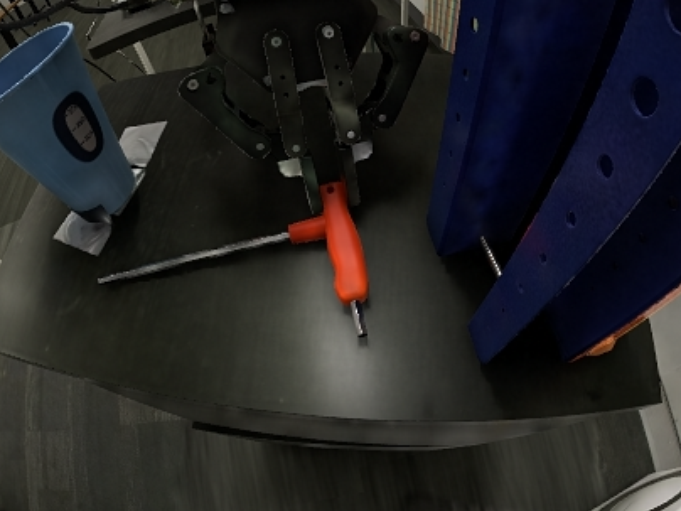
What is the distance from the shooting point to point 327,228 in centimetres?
21.6

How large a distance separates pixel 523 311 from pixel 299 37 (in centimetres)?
15.8

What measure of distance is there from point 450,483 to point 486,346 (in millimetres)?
1017

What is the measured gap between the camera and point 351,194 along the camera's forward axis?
221 millimetres

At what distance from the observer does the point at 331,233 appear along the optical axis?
214 millimetres

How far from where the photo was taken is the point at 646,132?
5.9cm

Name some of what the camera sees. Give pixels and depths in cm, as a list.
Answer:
- blue cup (85, 152): 20.4 cm
- blue rack (644, 155): 6.2 cm

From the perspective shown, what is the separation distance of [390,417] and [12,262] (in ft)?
1.046

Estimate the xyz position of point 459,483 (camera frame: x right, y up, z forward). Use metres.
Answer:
(0.349, -0.651, 0.949)

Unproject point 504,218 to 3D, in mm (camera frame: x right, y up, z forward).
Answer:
(90, 20, 199)

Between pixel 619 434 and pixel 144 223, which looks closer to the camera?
pixel 144 223

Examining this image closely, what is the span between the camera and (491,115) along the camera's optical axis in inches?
5.22

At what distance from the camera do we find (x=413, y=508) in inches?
36.39

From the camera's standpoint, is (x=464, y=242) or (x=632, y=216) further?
(x=464, y=242)

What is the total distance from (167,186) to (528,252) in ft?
0.812

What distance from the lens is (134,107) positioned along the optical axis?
330 millimetres

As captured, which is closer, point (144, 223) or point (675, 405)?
point (144, 223)

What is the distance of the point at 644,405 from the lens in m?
0.165
